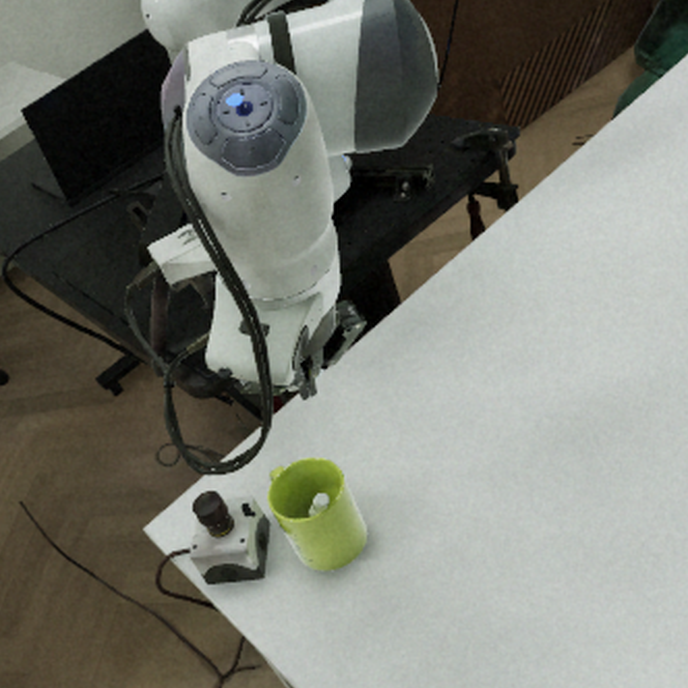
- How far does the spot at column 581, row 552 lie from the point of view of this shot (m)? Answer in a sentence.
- It's about 0.78 m away.
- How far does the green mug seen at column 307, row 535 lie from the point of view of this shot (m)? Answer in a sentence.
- It's about 0.79 m away.
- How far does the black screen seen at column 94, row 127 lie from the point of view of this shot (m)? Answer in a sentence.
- It's about 1.63 m away.
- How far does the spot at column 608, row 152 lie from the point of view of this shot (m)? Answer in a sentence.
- It's about 1.29 m away.
